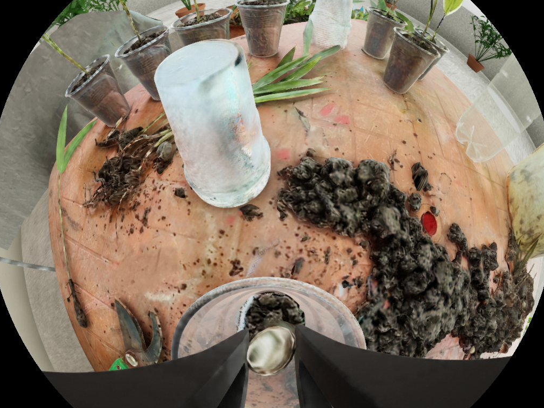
What distance is the point at (309, 66) from the camera at (mm)?
Around 191 mm.
I want the one farther from the camera, the point at (91, 77) or the point at (244, 83).
The point at (91, 77) is deeper.
At what distance from the camera does the point at (159, 327) appear (mm)?
The depth is 119 mm.
Find out if the point at (345, 373) is farther than 40 mm from the camera
no
how far away is the point at (221, 202) from the camera in this shot
[mm]
Around 150 mm.
Measure how far the point at (345, 373) and the point at (247, 188) are from each other. [mm]
roughly 132 mm
Compute the depth of the point at (247, 188) in camera coordinates. [mm]
143 mm.
